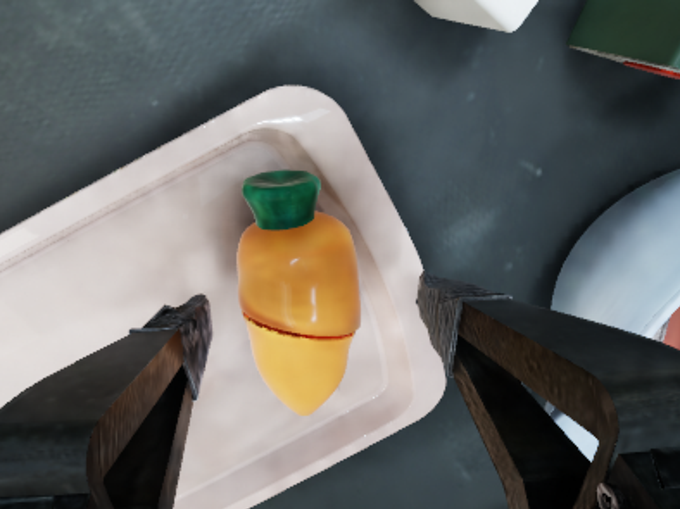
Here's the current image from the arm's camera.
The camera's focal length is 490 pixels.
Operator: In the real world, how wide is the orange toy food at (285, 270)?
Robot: 3.2 cm.
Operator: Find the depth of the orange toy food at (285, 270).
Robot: 12.4 cm.
